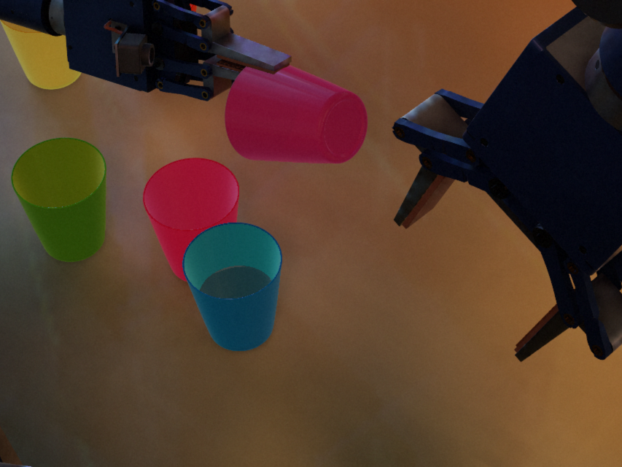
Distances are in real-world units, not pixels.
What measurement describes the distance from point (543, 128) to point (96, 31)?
744 millimetres

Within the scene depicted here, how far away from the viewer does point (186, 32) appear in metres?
1.41

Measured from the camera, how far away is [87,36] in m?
1.46

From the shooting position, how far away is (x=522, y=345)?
0.88 m

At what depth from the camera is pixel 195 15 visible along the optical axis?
54.68 inches

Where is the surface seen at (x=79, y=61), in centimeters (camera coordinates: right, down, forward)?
(-18.1, -13.4, 147.6)

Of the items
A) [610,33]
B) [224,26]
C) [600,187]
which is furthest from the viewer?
[224,26]

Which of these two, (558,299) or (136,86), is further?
(136,86)

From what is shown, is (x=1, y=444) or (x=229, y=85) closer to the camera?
(x=1, y=444)

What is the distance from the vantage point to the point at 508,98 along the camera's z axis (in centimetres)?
76.8

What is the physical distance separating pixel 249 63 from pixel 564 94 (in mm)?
662

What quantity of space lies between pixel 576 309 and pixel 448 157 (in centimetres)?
8.7

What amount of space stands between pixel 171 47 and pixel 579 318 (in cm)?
66.2

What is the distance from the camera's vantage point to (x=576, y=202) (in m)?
0.77

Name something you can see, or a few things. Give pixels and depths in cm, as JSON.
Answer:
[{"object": "blue plastic cup", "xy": [234, 303], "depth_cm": 144.0}, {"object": "pinkish-red plastic cup", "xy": [198, 207], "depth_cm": 156.6}, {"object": "green plastic cup", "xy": [66, 222], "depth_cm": 152.4}, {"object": "magenta plastic cup", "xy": [254, 108], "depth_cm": 136.7}]

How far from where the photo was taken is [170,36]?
1.41 meters

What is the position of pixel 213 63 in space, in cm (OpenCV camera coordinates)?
(-7.3, -12.7, 140.7)

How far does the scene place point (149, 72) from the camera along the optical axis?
144.1cm
